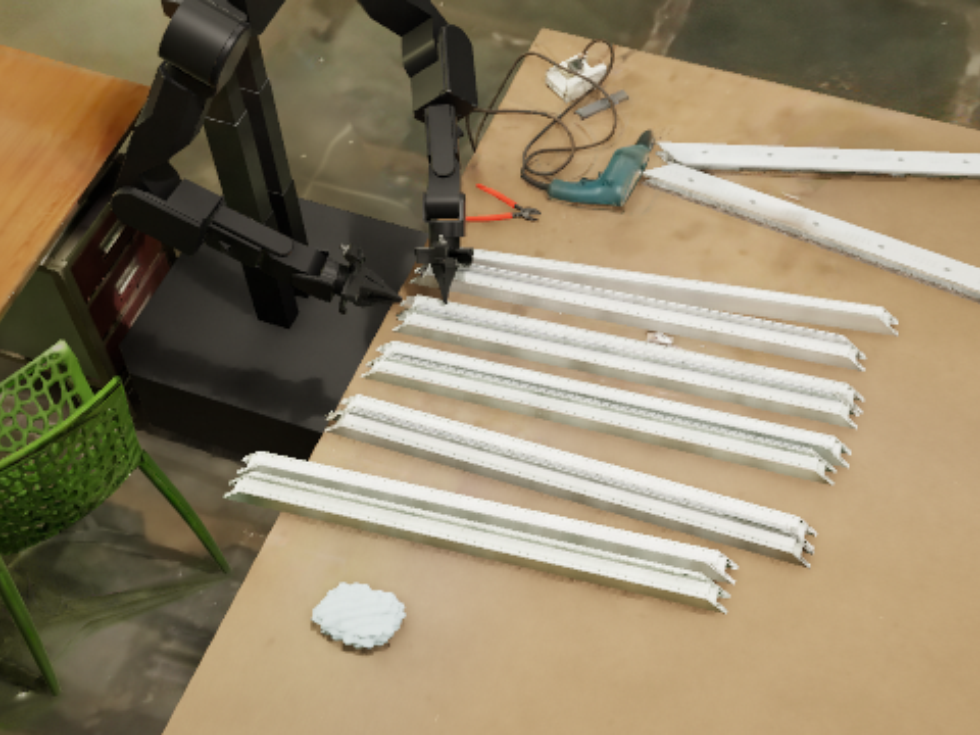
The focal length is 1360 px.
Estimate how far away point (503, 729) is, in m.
2.065
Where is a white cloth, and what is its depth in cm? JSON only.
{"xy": [378, 611], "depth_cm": 214.1}
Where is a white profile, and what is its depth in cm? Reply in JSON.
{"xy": [652, 507], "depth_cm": 225.0}
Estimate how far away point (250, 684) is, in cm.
210.3
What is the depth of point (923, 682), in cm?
211.5
